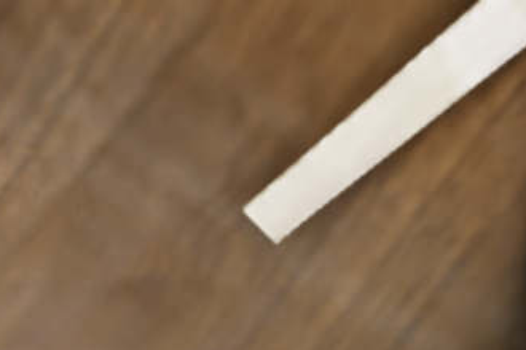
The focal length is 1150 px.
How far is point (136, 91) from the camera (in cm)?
22.8
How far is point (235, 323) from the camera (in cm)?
24.8
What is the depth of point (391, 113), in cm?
22.2
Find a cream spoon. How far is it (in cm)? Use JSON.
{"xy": [448, 80], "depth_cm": 21.7}
